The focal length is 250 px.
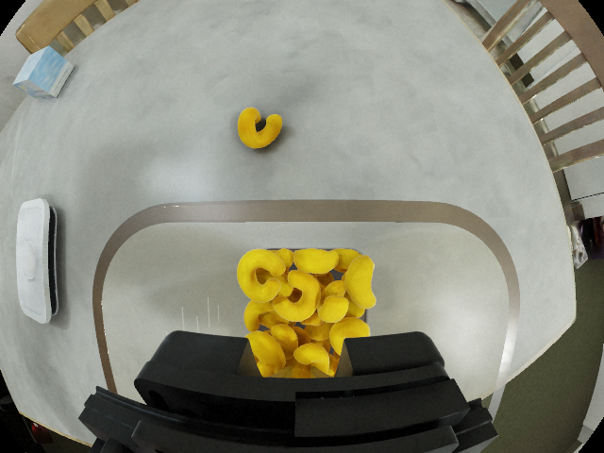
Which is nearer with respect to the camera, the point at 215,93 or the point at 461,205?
the point at 461,205

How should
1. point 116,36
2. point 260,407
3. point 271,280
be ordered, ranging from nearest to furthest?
point 260,407
point 271,280
point 116,36

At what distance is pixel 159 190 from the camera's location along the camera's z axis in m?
0.205

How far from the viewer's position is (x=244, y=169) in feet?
0.664

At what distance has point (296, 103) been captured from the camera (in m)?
0.207

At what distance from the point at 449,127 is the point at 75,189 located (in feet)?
1.419

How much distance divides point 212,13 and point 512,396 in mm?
1953

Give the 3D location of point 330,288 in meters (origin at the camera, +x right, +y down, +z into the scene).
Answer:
(0.018, 0.039, 0.150)

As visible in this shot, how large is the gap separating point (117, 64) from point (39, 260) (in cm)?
28.8

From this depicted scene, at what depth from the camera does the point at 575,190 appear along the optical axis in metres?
0.832

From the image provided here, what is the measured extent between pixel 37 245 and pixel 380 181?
40.2cm

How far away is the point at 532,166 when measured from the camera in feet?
0.625

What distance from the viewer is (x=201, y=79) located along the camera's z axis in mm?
215

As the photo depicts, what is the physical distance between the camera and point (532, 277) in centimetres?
17.9

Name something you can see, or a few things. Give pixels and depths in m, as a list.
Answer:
- yellow curved puff [262,258]: 0.143 m
- chair [498,31]: 0.340 m
- light blue tea box [71,69]: 0.236 m
- white rectangular container lid [46,303]: 0.171 m

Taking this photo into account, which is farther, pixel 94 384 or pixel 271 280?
pixel 94 384

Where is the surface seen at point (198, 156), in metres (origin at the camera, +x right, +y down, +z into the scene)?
(-0.095, -0.064, 0.206)

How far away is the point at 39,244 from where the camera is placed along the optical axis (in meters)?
0.178
